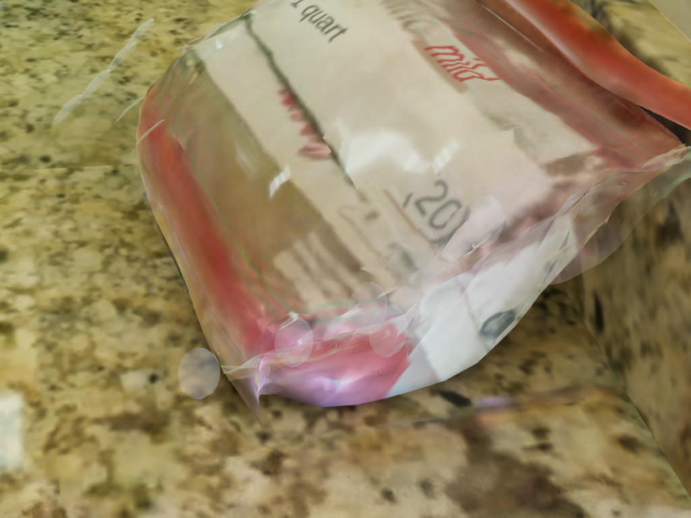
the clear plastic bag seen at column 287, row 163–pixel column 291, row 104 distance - 3.2 cm
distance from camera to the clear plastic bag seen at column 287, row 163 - 30.9 cm
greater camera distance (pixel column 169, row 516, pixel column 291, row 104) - Pixel column 291, row 104
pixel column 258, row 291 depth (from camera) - 29.3 cm
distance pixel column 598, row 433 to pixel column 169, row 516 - 13.4 cm
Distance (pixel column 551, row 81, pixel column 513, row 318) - 7.7 cm
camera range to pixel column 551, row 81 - 32.9 cm
